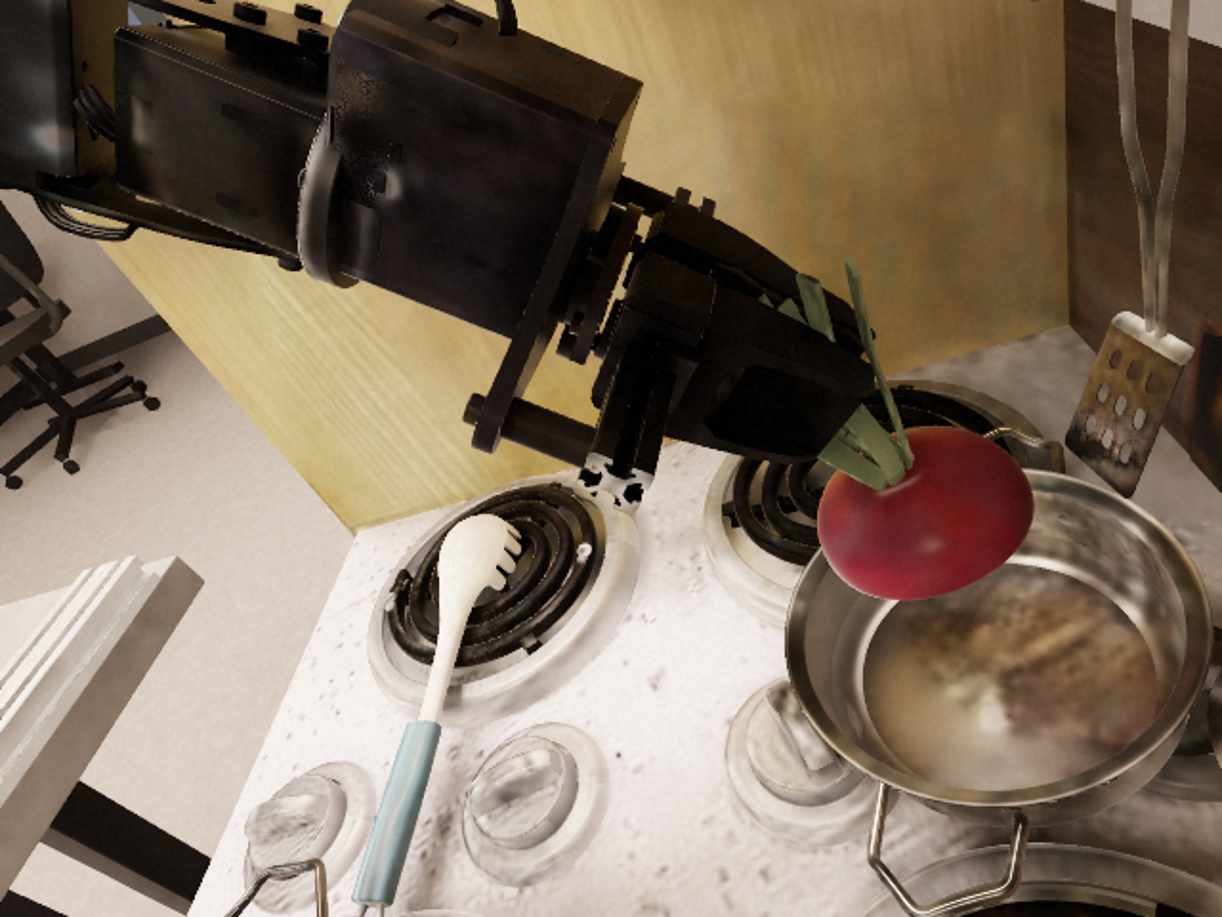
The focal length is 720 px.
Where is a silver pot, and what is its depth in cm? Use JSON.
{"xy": [1089, 593], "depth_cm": 20.5}
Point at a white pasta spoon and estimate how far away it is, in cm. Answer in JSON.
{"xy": [392, 822], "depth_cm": 23.7}
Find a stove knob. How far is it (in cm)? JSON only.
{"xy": [279, 820], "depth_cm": 26.1}
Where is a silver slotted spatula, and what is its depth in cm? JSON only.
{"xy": [1156, 346], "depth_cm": 16.1}
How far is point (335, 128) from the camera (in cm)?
11.9
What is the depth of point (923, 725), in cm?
20.5
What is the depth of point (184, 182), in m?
0.133
